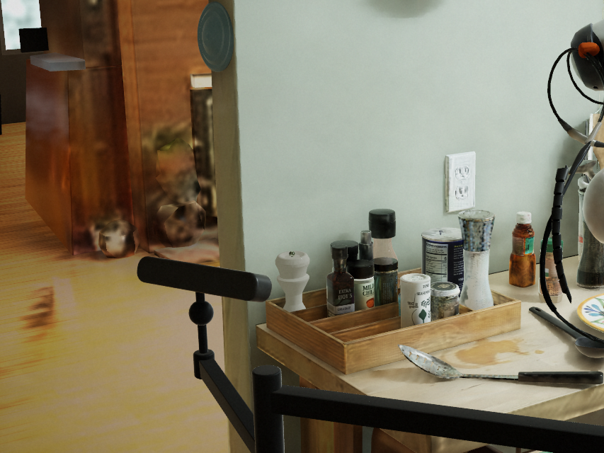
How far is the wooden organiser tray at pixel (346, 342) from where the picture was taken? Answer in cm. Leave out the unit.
168

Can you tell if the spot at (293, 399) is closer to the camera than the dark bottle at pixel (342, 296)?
Yes

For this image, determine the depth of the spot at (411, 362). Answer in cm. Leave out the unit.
166

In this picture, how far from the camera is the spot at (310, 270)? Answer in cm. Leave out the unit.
197

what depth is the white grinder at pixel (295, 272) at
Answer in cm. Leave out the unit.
184

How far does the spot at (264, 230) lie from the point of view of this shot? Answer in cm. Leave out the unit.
190

